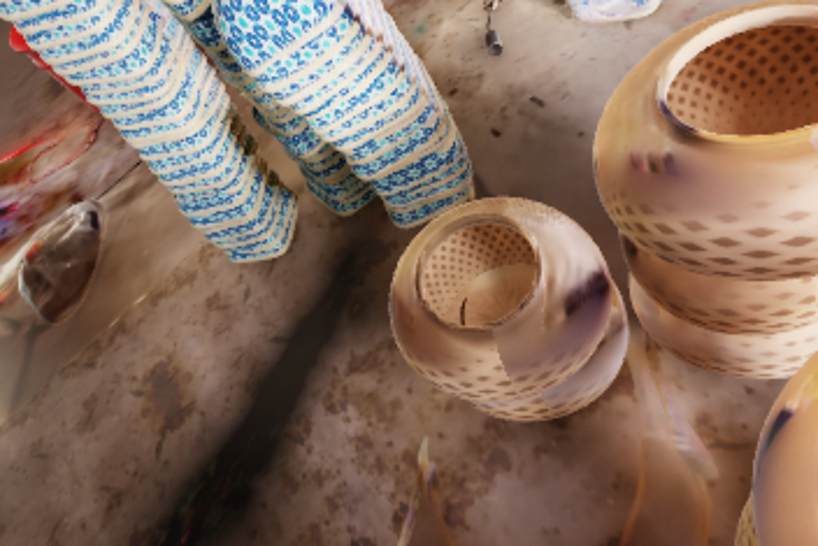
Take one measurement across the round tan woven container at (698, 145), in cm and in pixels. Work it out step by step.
Real size: about 31.2 cm
Edges: (761, 0), (816, 276)
Apparent size = sqrt((816 - 761)^2 + (276 - 0)^2) = 281 px
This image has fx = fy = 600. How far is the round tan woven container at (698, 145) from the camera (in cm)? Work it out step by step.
Depth = focal length * real size / apparent size = 600 * 31.2 / 281 = 66.6 cm
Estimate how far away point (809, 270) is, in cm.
61.0
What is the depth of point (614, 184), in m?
0.702
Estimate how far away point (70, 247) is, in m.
2.029
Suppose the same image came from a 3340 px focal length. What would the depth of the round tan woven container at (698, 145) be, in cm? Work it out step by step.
Depth = focal length * real size / apparent size = 3340 * 31.2 / 281 = 370.8 cm
